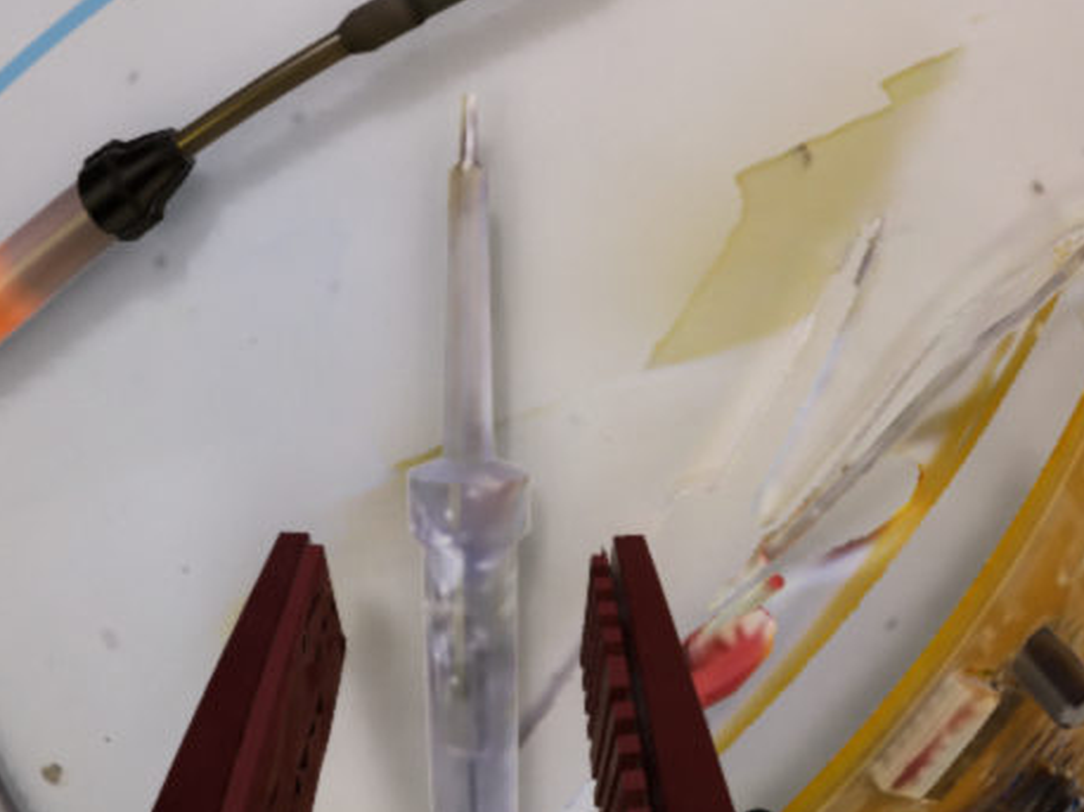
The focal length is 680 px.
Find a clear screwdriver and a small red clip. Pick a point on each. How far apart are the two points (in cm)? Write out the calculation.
Clear screwdriver: pixel (465, 656), depth ≈ 8.6 cm
Small red clip: pixel (737, 652), depth ≈ 9.1 cm
Gap across the image ≈ 4.0 cm
Depth gap = 9.1 − 8.6 = 0.5 cm
Distance = √(gap across the image² + depth gap²) = √(4.0² + 0.5²) = 4.0 cm
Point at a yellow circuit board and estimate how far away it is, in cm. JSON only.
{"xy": [1070, 723], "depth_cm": 5.4}
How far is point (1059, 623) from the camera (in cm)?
6.7
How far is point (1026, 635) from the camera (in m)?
0.07
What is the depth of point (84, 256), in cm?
9.1
